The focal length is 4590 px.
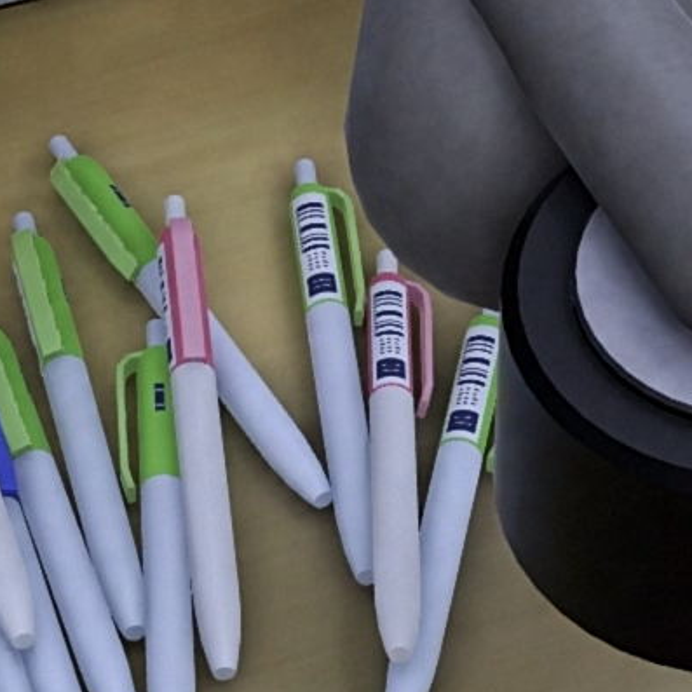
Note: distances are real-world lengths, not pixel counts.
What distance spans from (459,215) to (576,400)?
6.3 centimetres

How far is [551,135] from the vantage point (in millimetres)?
841

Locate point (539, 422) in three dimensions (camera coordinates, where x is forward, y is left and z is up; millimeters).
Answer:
(815, -34, -14)

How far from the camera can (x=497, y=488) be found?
0.860m

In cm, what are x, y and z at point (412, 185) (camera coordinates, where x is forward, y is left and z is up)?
(86.0, -1.2, 3.0)

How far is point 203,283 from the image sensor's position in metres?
1.106

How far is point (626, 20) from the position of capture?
32.69 inches

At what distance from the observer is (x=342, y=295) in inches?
43.95

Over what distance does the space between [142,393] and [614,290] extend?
29.2cm

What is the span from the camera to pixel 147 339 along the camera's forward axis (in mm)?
1110

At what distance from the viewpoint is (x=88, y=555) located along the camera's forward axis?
1.054m

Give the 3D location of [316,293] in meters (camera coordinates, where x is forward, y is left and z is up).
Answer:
(1.115, 0.007, 0.013)

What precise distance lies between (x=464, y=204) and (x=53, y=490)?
0.237 metres

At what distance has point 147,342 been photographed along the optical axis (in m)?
1.109

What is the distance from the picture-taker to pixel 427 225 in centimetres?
86.2
